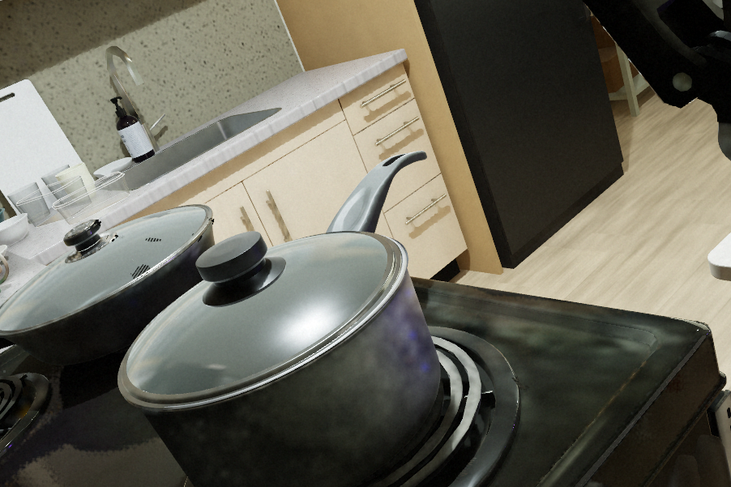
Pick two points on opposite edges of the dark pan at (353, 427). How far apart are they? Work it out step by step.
Physical span ≈ 16.5 cm
Edge pixels: (185, 474), (426, 324)
Span in pixels = √((426 − 185)² + (474 − 324)²) = 284 px
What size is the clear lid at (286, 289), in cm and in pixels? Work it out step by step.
Physical span ≈ 18.6 cm
Edge pixels: (118, 373), (388, 239)
Span in pixels = √((388 − 118)² + (373 − 239)²) = 301 px
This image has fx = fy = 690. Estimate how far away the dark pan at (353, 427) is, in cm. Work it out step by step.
Distance = focal length × physical span ÷ span in pixels = 690 × 16.5 ÷ 284 = 40.1 cm
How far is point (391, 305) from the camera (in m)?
0.38
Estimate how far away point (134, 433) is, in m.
0.57
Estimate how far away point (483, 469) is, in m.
0.37
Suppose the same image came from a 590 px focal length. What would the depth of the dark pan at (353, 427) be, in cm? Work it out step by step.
Distance = focal length × physical span ÷ span in pixels = 590 × 16.5 ÷ 284 = 34.3 cm
